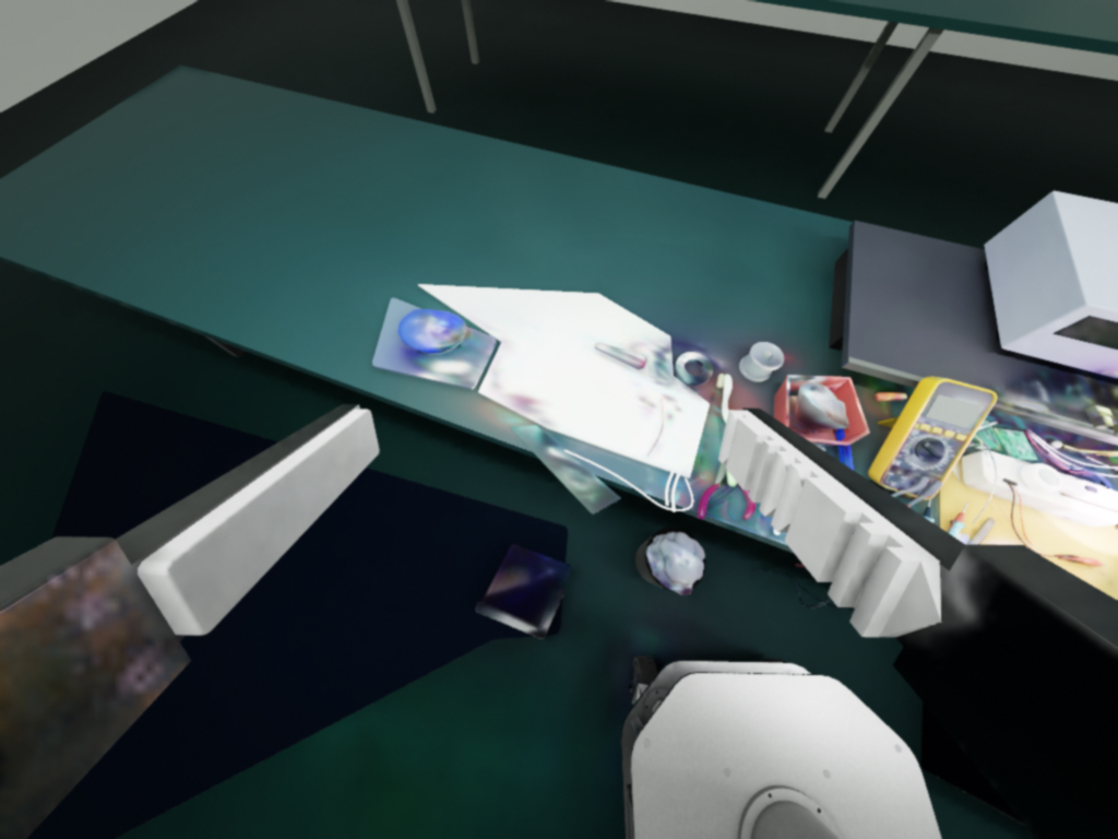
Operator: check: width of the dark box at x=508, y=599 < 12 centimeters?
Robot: No.
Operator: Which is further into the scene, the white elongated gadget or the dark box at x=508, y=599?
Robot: The dark box.
